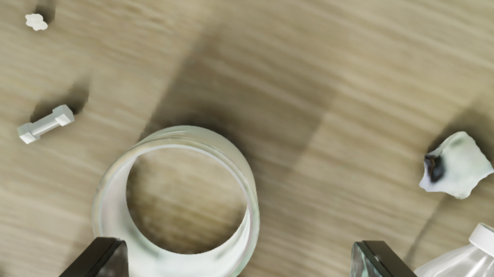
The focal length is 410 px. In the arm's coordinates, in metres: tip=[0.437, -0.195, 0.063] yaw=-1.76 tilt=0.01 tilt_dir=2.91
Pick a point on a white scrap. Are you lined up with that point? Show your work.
White scrap: pixel (464, 158)
Where the gripper would land: (239, 179)
Offset right in the image ~ 0.128 m
Offset up in the image ~ 0.003 m
Image right, in the arm's axes = (cos(yaw), sin(yaw)) = (cos(-1.76), sin(-1.76)) = (-0.188, -0.982)
Image up, in the arm's axes = (-sin(yaw), cos(yaw)) = (0.982, -0.188)
Move = offset right * image right + offset up * image up = 0.128 * (-0.188, -0.982) + 0.003 * (0.982, -0.188) = (-0.021, -0.126) m
Goal = tip + move = (0.437, -0.195) + (-0.021, -0.126) = (0.416, -0.321) m
Distance to move = sqrt((-0.021)**2 + (-0.126)**2) = 0.128 m
Lined up (within 0.02 m)? 0.128 >= 0.02, so no
